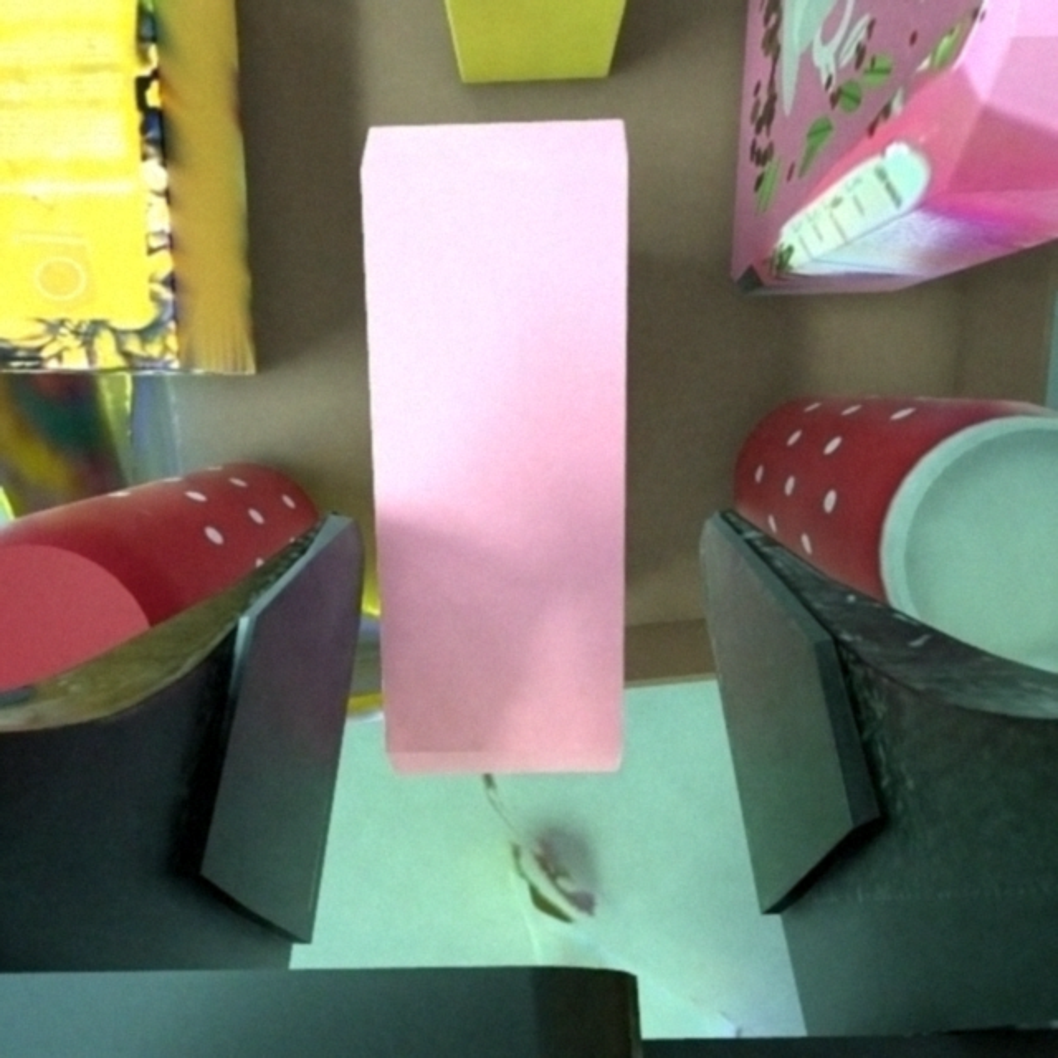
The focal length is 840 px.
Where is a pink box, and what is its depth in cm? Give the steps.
Location: (514, 280)
Edges: (493, 124), (504, 773)
Size in the image = sqrt((504 - 493)^2 + (773 - 124)^2) = 649 px
Physical size: about 11.7 cm
Distance from the camera = focal length * physical size / size in the image = 840 * 11.7 / 649 = 15.1 cm
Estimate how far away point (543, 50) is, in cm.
24.9
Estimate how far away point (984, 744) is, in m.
0.063
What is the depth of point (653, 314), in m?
0.286
